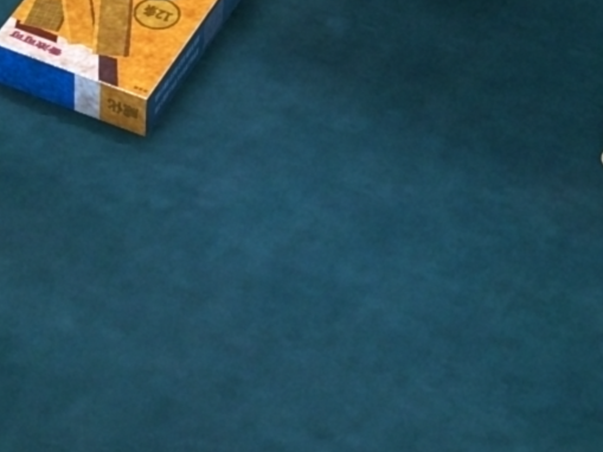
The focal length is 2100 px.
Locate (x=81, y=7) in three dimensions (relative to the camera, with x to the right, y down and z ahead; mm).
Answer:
(-113, -111, 1070)

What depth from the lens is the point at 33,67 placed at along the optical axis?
1.048 meters

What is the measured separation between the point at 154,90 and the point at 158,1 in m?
0.064

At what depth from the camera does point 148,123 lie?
3.434 feet

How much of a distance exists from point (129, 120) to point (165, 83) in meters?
0.026

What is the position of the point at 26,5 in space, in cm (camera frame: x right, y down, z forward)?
(-14.0, -11.2, 106.8)

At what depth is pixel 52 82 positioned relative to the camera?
3.444 ft

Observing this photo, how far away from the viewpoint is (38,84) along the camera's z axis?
1.055 meters

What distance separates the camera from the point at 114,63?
41.14 inches

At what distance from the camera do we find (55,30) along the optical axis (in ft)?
3.470

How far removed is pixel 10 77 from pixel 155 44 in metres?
0.076

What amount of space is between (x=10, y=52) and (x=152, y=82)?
7.4cm

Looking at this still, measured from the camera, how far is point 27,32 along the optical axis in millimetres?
1055

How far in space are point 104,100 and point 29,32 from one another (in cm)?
5.4

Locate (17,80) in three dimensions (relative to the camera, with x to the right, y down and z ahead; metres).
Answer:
(-0.144, -0.074, 1.059)

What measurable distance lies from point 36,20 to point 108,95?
0.059 meters

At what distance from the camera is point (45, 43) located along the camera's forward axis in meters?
1.051

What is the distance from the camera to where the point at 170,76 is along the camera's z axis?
41.43 inches
